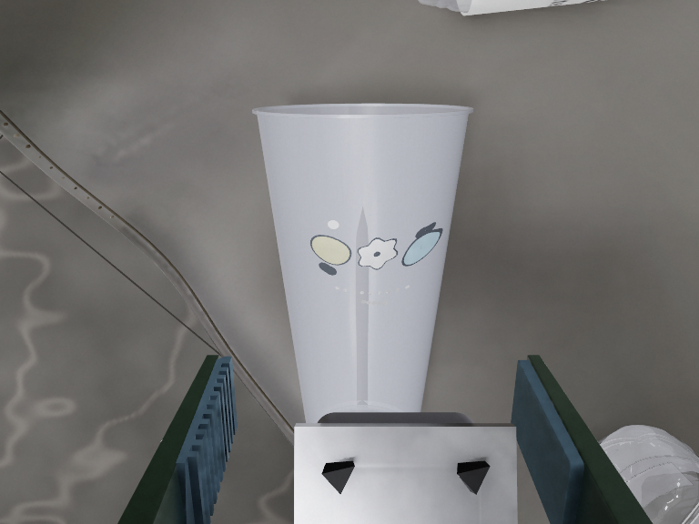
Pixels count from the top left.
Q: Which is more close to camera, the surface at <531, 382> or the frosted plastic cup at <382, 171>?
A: The surface at <531, 382>, I think.
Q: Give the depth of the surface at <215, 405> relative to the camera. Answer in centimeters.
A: Roughly 15.5 cm.
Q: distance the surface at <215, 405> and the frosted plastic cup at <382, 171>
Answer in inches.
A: It's about 3.8 in.
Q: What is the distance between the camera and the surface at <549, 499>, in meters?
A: 0.149 m.
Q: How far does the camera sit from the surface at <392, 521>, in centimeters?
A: The camera is 7.5 cm from the surface at <392, 521>.
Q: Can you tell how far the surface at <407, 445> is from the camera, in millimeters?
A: Roughly 75 mm from the viewpoint.
